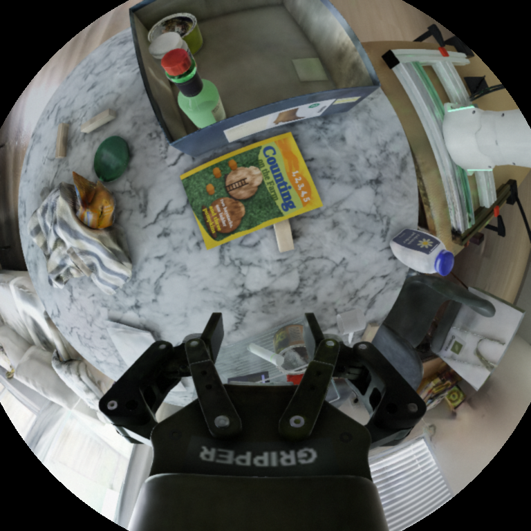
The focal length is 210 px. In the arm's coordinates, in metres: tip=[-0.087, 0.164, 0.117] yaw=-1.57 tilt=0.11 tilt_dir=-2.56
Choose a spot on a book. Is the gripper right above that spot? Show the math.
Book: pixel (244, 178)
Where the gripper would land: (257, 248)
Error right in the image: about -0.020 m
Error up in the image: about 0.116 m
Image right, in the arm's axes = (cos(yaw), sin(yaw)) = (cos(-1.57), sin(-1.57)) = (0.001, -1.000)
Image up, in the arm's axes = (-sin(yaw), cos(yaw)) = (1.000, 0.001)
Move = error right * image right + error up * image up = -0.020 * (0.001, -1.000) + 0.116 * (1.000, 0.001) = (0.116, 0.020) m
Target = tip + move = (-0.087, 0.164) + (0.116, 0.020) = (0.029, 0.184) m
Length of the move = sqrt(0.116^2 + 0.020^2) = 0.118 m
Lined up (within 0.02 m)? 0.118 >= 0.02, so no
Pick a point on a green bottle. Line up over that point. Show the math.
Green bottle: pixel (196, 101)
Where the gripper would land: (257, 248)
Error right in the image: about -0.069 m
Error up in the image: about 0.204 m
Image right, in the arm's axes = (cos(yaw), sin(yaw)) = (cos(-1.57), sin(-1.57)) = (0.001, -1.000)
Image up, in the arm's axes = (-sin(yaw), cos(yaw)) = (1.000, 0.001)
Move = error right * image right + error up * image up = -0.069 * (0.001, -1.000) + 0.204 * (1.000, 0.001) = (0.204, 0.069) m
Target = tip + move = (-0.087, 0.164) + (0.204, 0.069) = (0.117, 0.233) m
Length of the move = sqrt(0.204^2 + 0.069^2) = 0.215 m
Lined up before moving (within 0.02 m)? 0.215 >= 0.02, so no
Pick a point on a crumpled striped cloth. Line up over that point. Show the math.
Crumpled striped cloth: pixel (53, 238)
Where the gripper would land: (257, 248)
Error right in the image: about -0.407 m
Error up in the image: about 0.057 m
Image right, in the arm's axes = (cos(yaw), sin(yaw)) = (cos(-1.57), sin(-1.57)) = (0.001, -1.000)
Image up, in the arm's axes = (-sin(yaw), cos(yaw)) = (1.000, 0.001)
Move = error right * image right + error up * image up = -0.407 * (0.001, -1.000) + 0.057 * (1.000, 0.001) = (0.057, 0.407) m
Target = tip + move = (-0.087, 0.164) + (0.057, 0.407) = (-0.030, 0.571) m
Length of the move = sqrt(0.057^2 + 0.407^2) = 0.411 m
Lined up before moving (within 0.02 m)? 0.411 >= 0.02, so no
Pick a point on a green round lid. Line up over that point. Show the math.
Green round lid: pixel (111, 155)
Where the gripper would land: (257, 248)
Error right in the image: about -0.264 m
Error up in the image: about 0.188 m
Image right, in the arm's axes = (cos(yaw), sin(yaw)) = (cos(-1.57), sin(-1.57)) = (0.001, -1.000)
Image up, in the arm's axes = (-sin(yaw), cos(yaw)) = (1.000, 0.001)
Move = error right * image right + error up * image up = -0.264 * (0.001, -1.000) + 0.188 * (1.000, 0.001) = (0.188, 0.264) m
Target = tip + move = (-0.087, 0.164) + (0.188, 0.264) = (0.101, 0.428) m
Length of the move = sqrt(0.188^2 + 0.264^2) = 0.324 m
Lined up before moving (within 0.02 m)? 0.324 >= 0.02, so no
